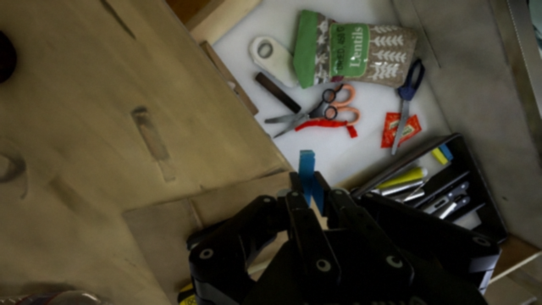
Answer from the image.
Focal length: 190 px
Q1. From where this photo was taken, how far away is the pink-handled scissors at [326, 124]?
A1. 395 mm.

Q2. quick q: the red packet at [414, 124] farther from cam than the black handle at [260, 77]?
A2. Yes.

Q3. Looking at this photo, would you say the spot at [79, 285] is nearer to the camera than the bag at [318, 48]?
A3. Yes.

